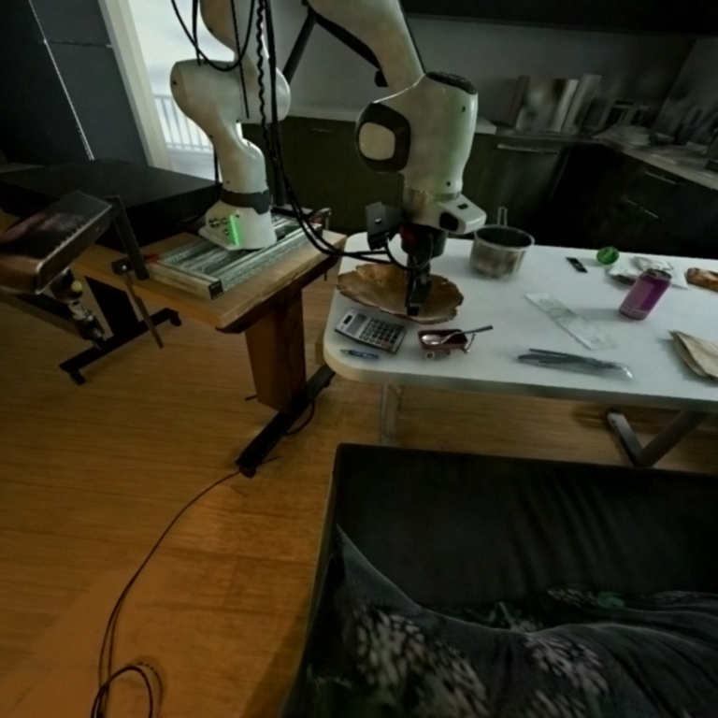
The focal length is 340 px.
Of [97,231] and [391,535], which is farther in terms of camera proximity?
[391,535]

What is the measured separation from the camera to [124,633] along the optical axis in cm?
92.0

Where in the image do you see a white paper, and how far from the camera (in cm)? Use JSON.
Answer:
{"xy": [592, 335], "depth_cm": 82.8}

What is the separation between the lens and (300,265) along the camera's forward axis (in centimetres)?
98.3

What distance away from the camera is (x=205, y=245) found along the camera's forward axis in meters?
0.97

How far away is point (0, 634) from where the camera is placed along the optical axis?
2.965 feet

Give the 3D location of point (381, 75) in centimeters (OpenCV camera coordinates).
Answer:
(6.8, -84.0, 100.5)

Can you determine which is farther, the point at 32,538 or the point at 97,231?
the point at 32,538

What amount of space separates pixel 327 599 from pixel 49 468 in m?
1.43

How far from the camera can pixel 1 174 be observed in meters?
1.10

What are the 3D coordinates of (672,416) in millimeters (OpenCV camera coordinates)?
(1526, 280, 1652)

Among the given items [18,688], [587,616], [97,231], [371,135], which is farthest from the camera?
[18,688]

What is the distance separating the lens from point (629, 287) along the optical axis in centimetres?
103.9

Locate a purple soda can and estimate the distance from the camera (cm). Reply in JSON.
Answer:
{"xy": [640, 308], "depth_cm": 86.5}

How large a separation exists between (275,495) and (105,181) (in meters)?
1.20

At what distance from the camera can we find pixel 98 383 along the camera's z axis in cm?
158.6

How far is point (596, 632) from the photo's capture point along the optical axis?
17.09 inches

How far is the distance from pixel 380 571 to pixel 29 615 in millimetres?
1058

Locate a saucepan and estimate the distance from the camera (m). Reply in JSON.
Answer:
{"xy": [507, 249], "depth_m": 0.952}

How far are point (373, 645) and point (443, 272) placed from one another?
3.021 feet
